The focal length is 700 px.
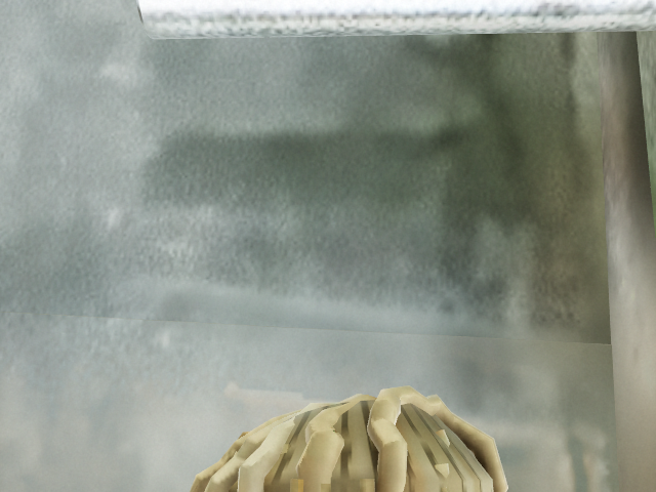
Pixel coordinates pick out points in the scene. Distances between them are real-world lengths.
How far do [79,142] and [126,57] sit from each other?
0.037m

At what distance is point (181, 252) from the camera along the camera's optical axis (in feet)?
0.794

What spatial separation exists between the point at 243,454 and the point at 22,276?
19.2 cm

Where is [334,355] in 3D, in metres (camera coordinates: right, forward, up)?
(0.002, 0.228, -0.036)

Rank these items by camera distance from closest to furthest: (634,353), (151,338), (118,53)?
(634,353) → (151,338) → (118,53)

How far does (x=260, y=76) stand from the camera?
0.848 ft

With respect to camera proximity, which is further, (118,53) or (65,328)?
(118,53)

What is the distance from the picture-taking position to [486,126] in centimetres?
24.7

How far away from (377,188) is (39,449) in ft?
0.462

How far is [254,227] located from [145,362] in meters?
0.058

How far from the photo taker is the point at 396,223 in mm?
240

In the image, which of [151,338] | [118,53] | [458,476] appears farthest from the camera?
[118,53]

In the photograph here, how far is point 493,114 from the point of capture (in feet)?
0.814

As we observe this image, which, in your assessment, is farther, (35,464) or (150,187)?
(150,187)

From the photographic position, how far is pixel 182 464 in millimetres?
221

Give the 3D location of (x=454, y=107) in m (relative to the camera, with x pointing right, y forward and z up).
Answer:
(0.045, 0.250, 0.050)

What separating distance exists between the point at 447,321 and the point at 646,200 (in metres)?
0.070

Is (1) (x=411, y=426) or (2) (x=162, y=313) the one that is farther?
(2) (x=162, y=313)

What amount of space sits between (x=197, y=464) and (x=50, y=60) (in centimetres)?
15.9

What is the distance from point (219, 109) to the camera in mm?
256

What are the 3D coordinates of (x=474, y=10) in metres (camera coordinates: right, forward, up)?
(0.033, 0.158, 0.053)

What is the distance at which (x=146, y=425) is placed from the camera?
0.226m

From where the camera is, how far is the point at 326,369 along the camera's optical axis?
0.744 feet
